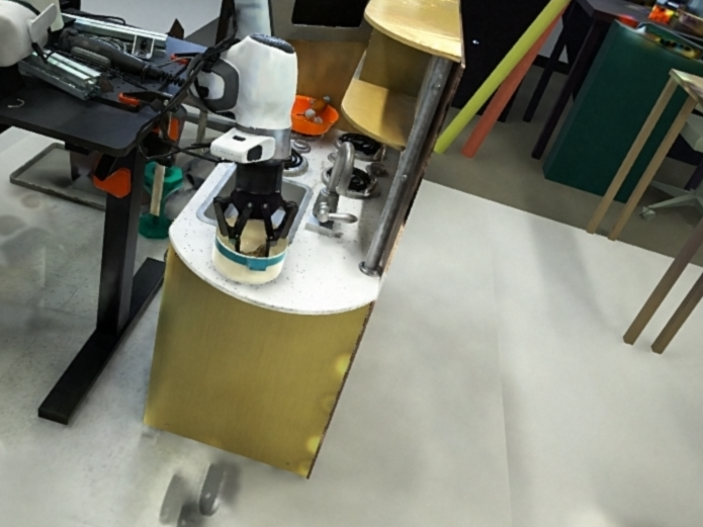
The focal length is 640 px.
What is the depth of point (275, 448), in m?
1.40
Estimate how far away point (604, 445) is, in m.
1.74
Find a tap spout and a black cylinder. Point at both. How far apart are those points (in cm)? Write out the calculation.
Tap spout: pixel (340, 163), depth ~ 118.4 cm
Black cylinder: pixel (93, 55), depth ~ 120.8 cm
Gap in the image plane ~ 51.2 cm
Depth gap = 120.8 - 118.4 = 2.4 cm
Distance = sqrt(gap in the image plane**2 + depth gap**2) = sqrt(51.2**2 + 2.4**2) = 51.3 cm
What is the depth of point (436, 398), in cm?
173.8
